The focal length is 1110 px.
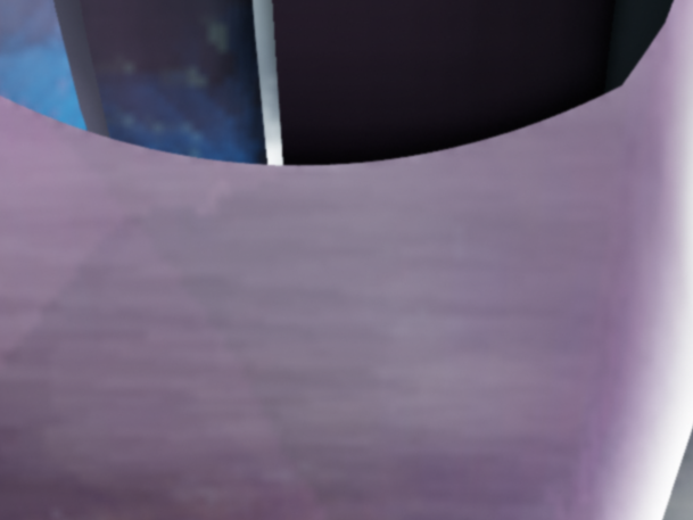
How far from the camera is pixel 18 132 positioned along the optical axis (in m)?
0.017

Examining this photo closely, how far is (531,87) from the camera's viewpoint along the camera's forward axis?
0.023 meters

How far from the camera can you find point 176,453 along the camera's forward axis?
22 millimetres

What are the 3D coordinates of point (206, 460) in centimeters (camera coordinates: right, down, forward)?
(-0.3, 0.4, 2.2)

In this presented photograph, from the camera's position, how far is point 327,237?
0.019m

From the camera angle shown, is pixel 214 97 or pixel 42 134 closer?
pixel 42 134

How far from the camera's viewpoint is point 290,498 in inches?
0.90

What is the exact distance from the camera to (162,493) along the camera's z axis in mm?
23

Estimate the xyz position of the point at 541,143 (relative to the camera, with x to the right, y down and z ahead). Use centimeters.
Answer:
(0.3, -0.2, 1.8)

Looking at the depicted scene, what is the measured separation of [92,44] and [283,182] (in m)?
0.021

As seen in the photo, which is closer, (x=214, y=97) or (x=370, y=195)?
(x=370, y=195)

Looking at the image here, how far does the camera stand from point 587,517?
0.024 m

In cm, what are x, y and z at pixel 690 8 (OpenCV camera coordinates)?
(0.5, -0.4, 1.7)

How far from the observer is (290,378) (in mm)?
21

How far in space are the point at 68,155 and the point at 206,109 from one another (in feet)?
0.073

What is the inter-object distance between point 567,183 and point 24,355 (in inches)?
0.40

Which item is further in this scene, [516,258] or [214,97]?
[214,97]

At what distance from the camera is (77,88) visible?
4.0 cm
